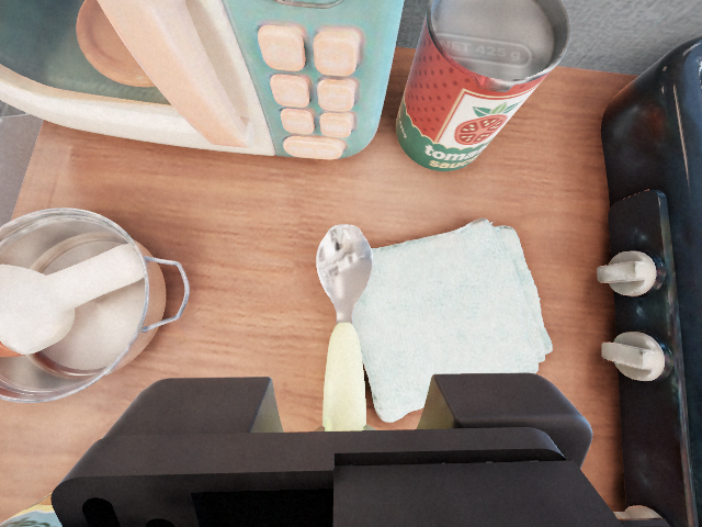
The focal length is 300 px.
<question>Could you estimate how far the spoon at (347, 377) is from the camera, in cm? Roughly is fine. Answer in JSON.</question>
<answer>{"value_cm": 14}</answer>
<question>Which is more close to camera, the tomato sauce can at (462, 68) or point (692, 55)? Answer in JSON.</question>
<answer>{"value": "tomato sauce can at (462, 68)"}</answer>
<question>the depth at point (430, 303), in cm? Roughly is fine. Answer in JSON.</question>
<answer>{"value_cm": 18}</answer>
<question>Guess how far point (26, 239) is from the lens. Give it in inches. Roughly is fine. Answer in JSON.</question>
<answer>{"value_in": 7}</answer>
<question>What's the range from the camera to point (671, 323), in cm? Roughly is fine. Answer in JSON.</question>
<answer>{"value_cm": 16}</answer>
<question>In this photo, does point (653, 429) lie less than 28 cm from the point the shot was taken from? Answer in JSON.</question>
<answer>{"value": true}</answer>
